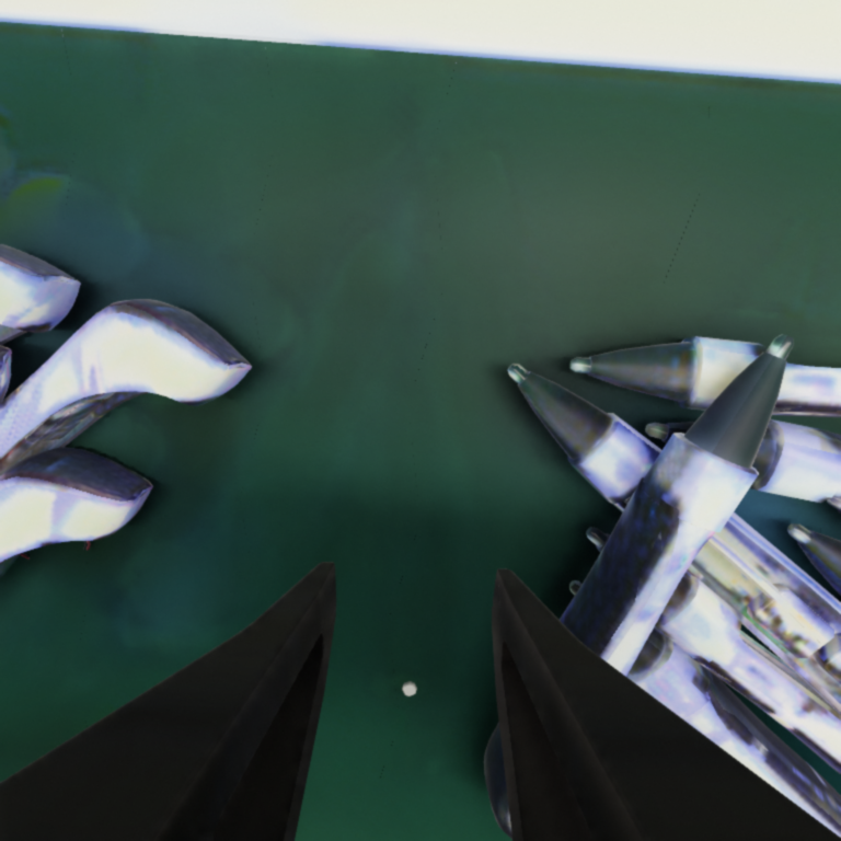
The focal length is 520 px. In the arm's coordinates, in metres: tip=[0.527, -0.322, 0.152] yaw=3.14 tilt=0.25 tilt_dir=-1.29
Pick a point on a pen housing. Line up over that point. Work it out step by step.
Pen housing: pixel (646, 569)
Where the gripper would land: (432, 494)
Gap right in the image ~ 0.060 m
Gap up in the image ~ -0.005 m
Image right, in the arm's axes = (cos(yaw), sin(yaw)) = (cos(3.14), sin(3.14)) = (-1.000, 0.002)
Image up, in the arm's axes = (-sin(yaw), cos(yaw)) = (-0.002, -1.000)
Move = gap right * image right + gap up * image up = 0.060 * (-1.000, 0.002) + (-0.005) * (-0.002, -1.000) = (-0.060, 0.005) m
New position = tip + move = (0.527, -0.322) + (-0.060, 0.005) = (0.467, -0.317) m
Distance to move = sqrt((-0.060)**2 + 0.005**2) = 0.060 m
Lined up to begin with (within 0.02 m)? 0.060 >= 0.02, so no
